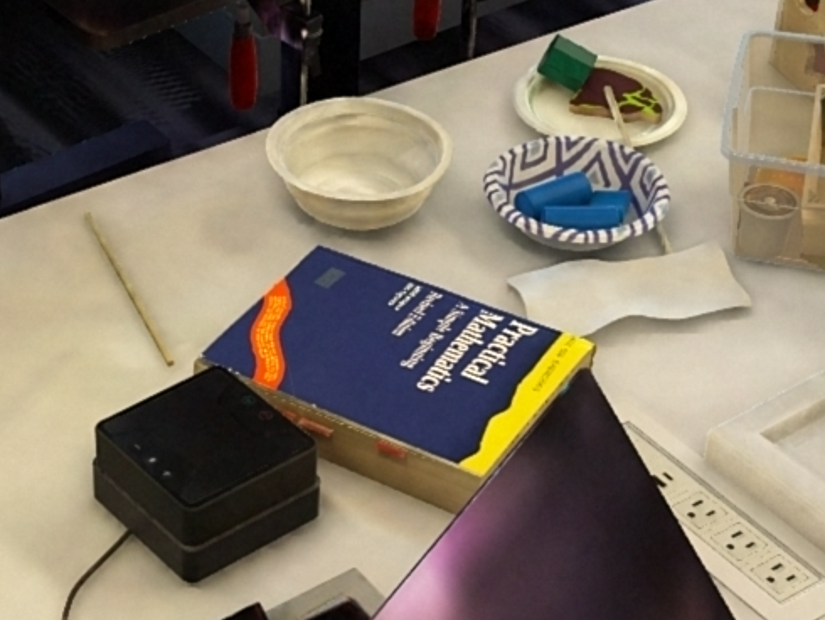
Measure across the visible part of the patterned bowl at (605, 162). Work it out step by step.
Actual span ≈ 15.1 cm
Edges: (484, 193), (669, 193)
Apparent span = 669 − 484 = 185 px
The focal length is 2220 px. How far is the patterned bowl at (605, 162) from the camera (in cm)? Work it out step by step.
Depth = focal length × actual span / apparent span = 2220 × 15.1 / 185 = 181.2 cm
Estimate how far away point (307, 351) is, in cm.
166.3
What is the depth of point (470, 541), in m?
1.32
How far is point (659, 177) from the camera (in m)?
1.84
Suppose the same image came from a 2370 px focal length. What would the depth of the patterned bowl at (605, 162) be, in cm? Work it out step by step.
Depth = focal length × actual span / apparent span = 2370 × 15.1 / 185 = 193.4 cm
